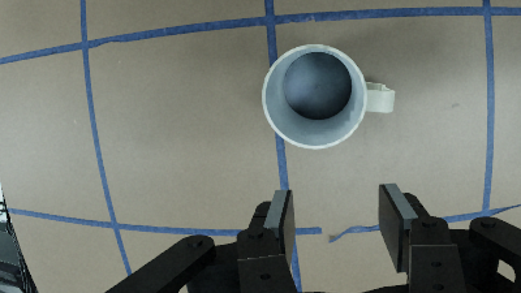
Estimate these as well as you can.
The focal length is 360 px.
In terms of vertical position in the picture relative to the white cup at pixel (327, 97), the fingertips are further down.
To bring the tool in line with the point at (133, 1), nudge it left.
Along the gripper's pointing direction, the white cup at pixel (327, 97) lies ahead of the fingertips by 9 in.
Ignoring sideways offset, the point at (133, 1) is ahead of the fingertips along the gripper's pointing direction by 10 in.
